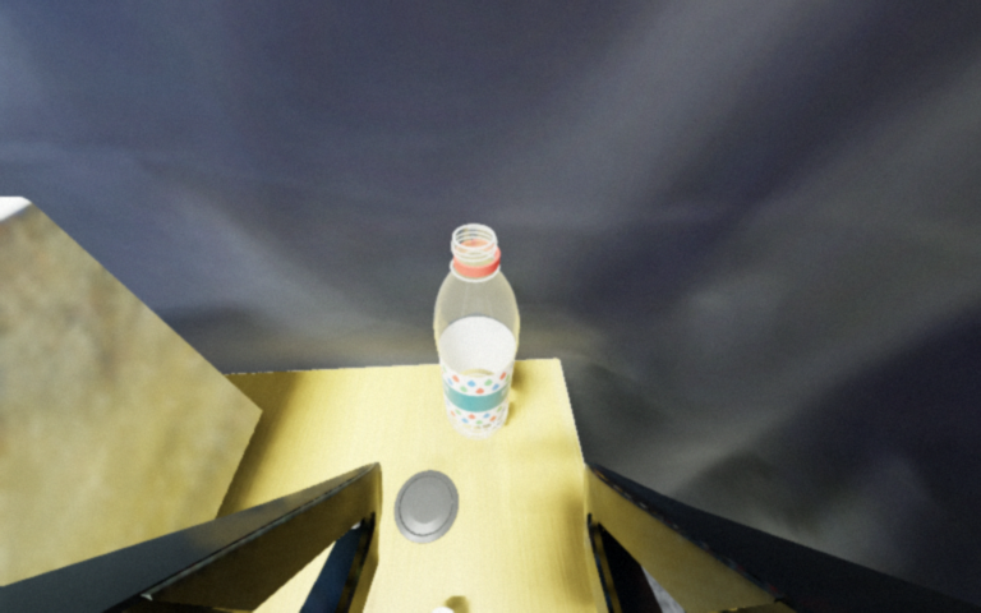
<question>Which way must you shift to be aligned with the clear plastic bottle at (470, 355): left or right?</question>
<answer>left</answer>
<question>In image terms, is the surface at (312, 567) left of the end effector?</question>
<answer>Yes.</answer>
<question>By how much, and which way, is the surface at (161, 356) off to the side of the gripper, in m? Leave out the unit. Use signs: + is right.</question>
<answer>-0.223</answer>
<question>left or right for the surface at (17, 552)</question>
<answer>left</answer>
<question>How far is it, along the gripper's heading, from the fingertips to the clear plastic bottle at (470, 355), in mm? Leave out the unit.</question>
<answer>146</answer>
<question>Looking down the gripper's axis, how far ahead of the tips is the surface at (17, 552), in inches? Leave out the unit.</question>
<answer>2.4</answer>
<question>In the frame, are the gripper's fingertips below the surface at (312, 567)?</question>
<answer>No.</answer>
